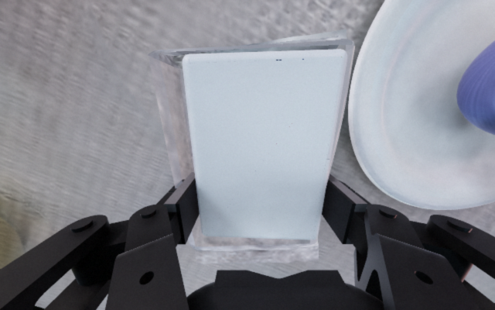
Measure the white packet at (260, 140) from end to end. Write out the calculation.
Real size ≈ 14.9 cm
Opposite edges: (250, 44), (274, 262)
Size in the image = √((274 - 250)² + (262 - 44)²) = 219 px
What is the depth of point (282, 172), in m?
0.079
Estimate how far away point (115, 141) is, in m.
0.110
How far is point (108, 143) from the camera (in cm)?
11.0
